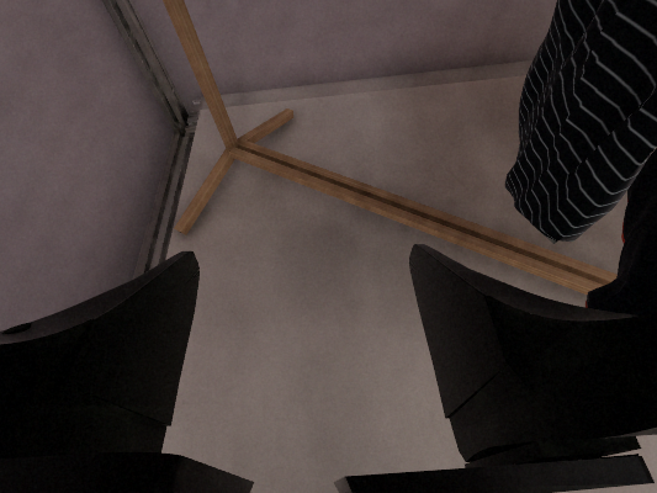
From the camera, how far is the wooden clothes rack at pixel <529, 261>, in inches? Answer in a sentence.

The wooden clothes rack at pixel <529, 261> sits 14.9 in from the camera.

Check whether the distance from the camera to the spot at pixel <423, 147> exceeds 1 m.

no

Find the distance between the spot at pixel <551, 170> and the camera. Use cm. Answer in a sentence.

The spot at pixel <551, 170> is at a depth of 15.3 cm.

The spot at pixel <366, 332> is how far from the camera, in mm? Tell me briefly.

The spot at pixel <366, 332> sits 407 mm from the camera.

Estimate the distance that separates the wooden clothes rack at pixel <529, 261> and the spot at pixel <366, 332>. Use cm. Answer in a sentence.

The 3D distance between the wooden clothes rack at pixel <529, 261> and the spot at pixel <366, 332> comes to 18.7 cm.

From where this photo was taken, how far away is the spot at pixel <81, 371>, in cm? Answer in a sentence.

The spot at pixel <81, 371> lies at roughly 8.0 cm from the camera.

